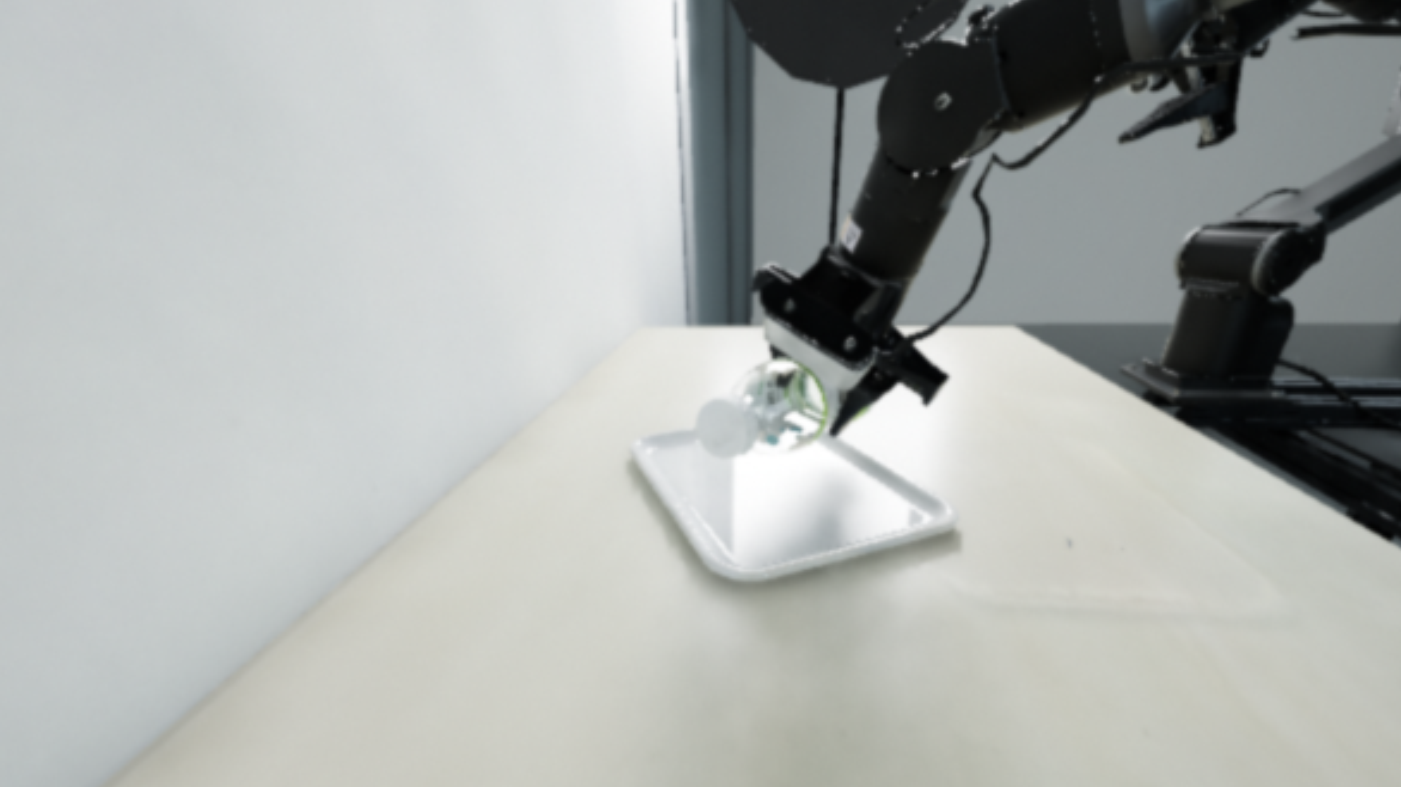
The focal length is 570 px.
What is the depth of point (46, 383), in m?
0.225
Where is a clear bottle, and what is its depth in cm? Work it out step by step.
Position in the image: (790, 405)
Endpoints: (771, 361), (807, 446)
Apparent size = √((807 - 771)² + (446 - 361)²) = 92 px
True size ≈ 6.6 cm
Distance = focal length × true size / apparent size = 570 × 6.6 / 92 = 40.9 cm
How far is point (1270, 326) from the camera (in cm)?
59.9
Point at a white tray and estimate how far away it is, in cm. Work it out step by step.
Position in the image: (861, 515)
Endpoints: (664, 502), (955, 507)
Apparent size = √((955 - 664)² + (507 - 502)²) = 291 px
True size ≈ 21.7 cm
Distance = focal length × true size / apparent size = 570 × 21.7 / 291 = 42.5 cm
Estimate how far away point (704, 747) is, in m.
0.257
